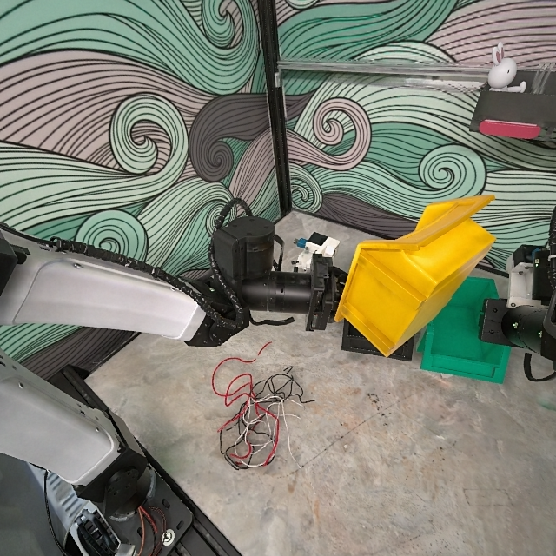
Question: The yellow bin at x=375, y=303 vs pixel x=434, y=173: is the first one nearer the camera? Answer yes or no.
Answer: Yes.

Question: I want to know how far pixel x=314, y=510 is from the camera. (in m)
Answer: About 0.421 m.

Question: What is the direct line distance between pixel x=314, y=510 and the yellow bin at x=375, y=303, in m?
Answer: About 0.305 m.

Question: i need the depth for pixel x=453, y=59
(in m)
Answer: About 0.561 m.

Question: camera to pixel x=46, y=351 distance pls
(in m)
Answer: About 0.590 m.

